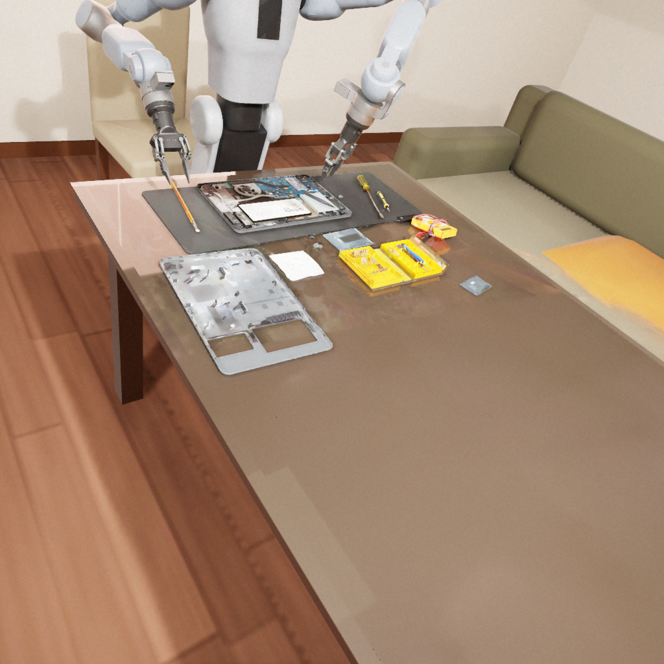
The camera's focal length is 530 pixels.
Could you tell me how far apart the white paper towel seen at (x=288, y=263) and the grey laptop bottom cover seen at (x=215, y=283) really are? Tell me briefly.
Just about 0.7 feet.
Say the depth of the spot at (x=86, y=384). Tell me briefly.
5.9 feet, roughly.
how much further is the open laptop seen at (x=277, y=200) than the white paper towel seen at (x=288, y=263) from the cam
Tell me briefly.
Approximately 0.6 feet.
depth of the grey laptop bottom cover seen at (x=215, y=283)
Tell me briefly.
Estimated at 3.8 feet.
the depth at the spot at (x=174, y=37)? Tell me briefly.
Maybe 7.5 feet.
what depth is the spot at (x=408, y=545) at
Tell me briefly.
The depth is 2.6 feet.
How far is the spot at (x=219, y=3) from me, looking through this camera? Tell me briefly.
About 4.5 feet.
